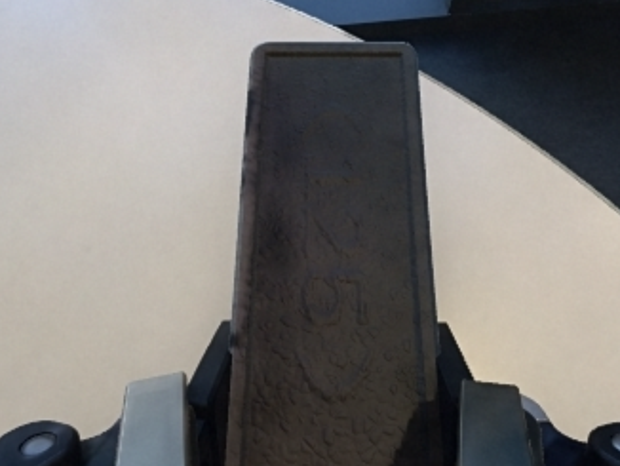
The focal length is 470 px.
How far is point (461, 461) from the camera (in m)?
0.062
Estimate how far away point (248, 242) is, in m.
0.117
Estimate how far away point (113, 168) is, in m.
0.180
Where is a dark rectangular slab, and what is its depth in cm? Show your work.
Pixel: (369, 417)
Edge pixels: (234, 277), (433, 277)
Apparent span = 433 - 234 = 199 px
True span ≈ 4.8 cm
Depth = focal length * true span / apparent span = 470 * 4.8 / 199 = 11.3 cm
